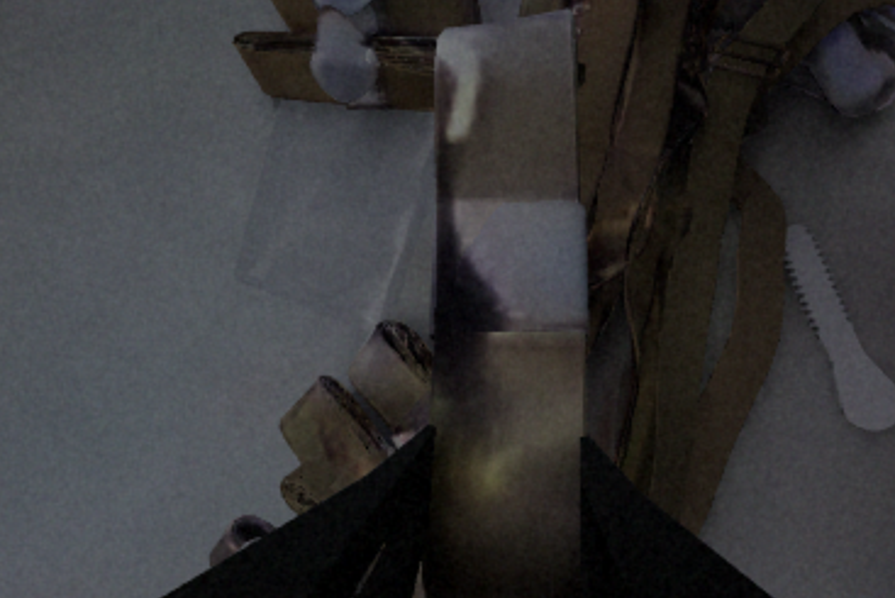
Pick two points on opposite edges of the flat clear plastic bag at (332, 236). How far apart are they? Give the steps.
Real span ≈ 18.8 cm
Edge pixels: (313, 309), (366, 109)
Span in the image = √((366 - 313)² + (309 - 109)²) = 207 px
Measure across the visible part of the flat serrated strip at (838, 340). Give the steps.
Real span ≈ 16.6 cm
Edge pixels: (785, 241), (886, 429)
Span in the image = √((886 - 785)² + (429 - 241)²) = 213 px
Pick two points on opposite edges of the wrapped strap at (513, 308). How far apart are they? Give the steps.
Real span ≈ 4.7 cm
Edge pixels: (429, 306), (587, 310)
Span in the image = √((587 - 429)² + (310 - 306)²) = 158 px
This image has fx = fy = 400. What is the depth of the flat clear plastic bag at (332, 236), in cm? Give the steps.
Depth = focal length · real span / span in the image = 400 · 18.8 / 207 = 36.3 cm
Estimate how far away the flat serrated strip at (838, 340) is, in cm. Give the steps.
Depth = focal length · real span / span in the image = 400 · 16.6 / 213 = 31.2 cm
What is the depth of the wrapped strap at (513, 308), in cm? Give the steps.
Depth = focal length · real span / span in the image = 400 · 4.7 / 158 = 11.9 cm
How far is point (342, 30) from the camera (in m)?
0.305
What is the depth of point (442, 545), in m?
0.108
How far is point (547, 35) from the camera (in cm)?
12.8
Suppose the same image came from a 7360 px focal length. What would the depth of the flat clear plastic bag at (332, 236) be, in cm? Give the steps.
Depth = focal length · real span / span in the image = 7360 · 18.8 / 207 = 668.4 cm
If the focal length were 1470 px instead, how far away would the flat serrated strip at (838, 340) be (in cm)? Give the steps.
Depth = focal length · real span / span in the image = 1470 · 16.6 / 213 = 114.6 cm
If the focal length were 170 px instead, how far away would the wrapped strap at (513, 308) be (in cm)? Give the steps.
Depth = focal length · real span / span in the image = 170 · 4.7 / 158 = 5.1 cm
